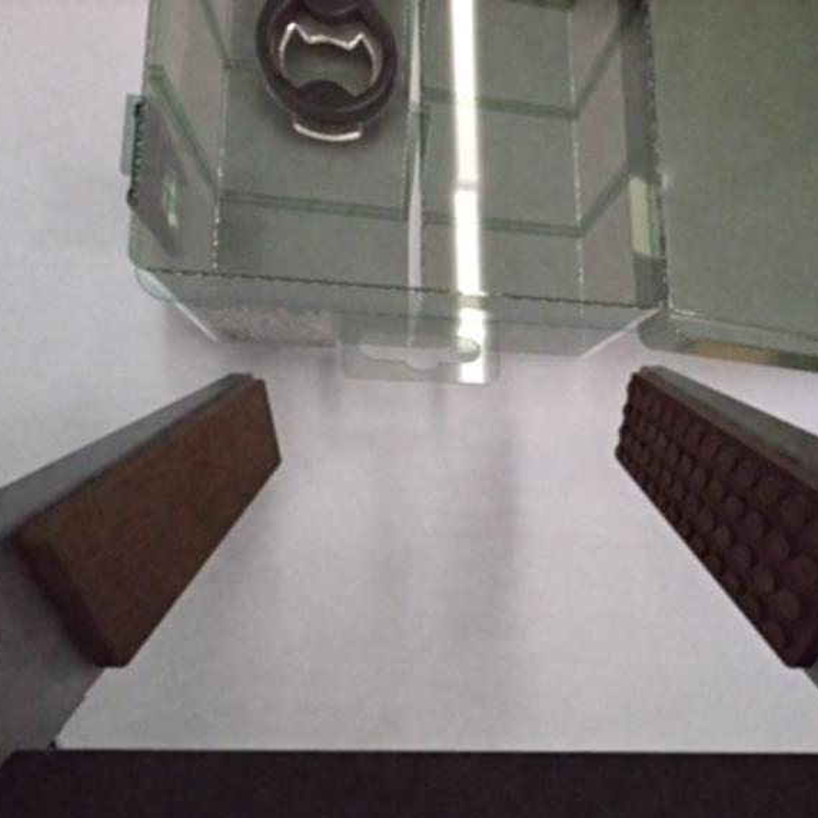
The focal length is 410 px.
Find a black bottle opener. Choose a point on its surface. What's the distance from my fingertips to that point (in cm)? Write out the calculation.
Where the fingertips would meet: pixel (444, 400), depth ≈ 10.1 cm
Black bottle opener: pixel (279, 19), depth ≈ 13.4 cm
Ahead = object depth − fingertip depth = 13.4 − 10.1 = 3.3 cm
Right of the fingertips ≈ -5.3 cm
Down from the fingertips ≈ -12.9 cm
Distance = √(ahead² + right² + down²) = √(3.3² + (-5.3)² + (-12.9)²) = 14.3 cm
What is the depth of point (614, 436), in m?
0.147
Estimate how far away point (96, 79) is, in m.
0.134
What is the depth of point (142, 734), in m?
0.115
